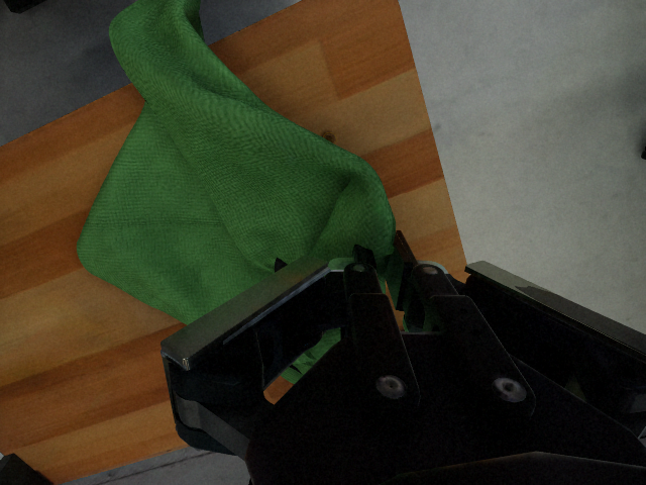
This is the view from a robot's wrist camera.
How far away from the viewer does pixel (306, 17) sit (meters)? Approximately 0.168 m.
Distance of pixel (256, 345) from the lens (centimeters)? I'd estimate 9.0 cm.
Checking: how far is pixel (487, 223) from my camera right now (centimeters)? Its depth is about 83.6 cm.
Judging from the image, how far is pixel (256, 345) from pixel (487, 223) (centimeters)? About 84.9 cm.
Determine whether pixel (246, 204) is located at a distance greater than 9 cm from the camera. Yep.
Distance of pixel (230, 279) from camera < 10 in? Yep.
